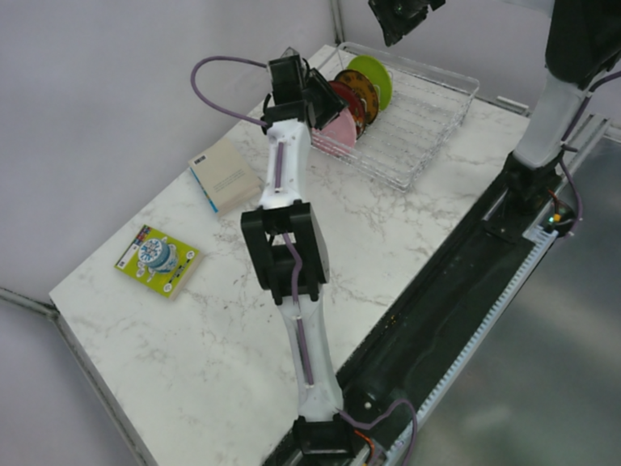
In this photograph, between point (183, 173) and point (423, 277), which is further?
point (183, 173)

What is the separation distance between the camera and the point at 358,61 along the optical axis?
38.39 inches

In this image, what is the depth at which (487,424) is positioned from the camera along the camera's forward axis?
627mm

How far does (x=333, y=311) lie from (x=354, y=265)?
11.1cm

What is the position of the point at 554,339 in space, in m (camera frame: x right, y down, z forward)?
(0.431, 0.188, 0.667)

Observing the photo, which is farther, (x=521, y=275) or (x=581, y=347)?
(x=521, y=275)

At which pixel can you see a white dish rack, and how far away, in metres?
(434, 141), 0.800 metres

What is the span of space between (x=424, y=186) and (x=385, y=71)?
0.305 m

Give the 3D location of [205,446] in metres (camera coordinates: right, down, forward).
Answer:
(-0.198, 0.403, 0.713)

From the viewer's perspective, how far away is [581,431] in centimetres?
59.4

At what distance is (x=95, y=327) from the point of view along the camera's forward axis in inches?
35.38

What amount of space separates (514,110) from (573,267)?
0.449 m

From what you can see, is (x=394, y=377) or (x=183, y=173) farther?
(x=183, y=173)

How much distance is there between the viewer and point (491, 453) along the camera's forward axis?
607 mm

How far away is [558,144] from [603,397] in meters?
0.419

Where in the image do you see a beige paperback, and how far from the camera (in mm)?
(238, 178), 974 mm

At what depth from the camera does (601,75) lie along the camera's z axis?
0.522 m

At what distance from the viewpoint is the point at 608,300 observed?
26.67 inches

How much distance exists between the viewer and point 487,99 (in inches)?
39.30
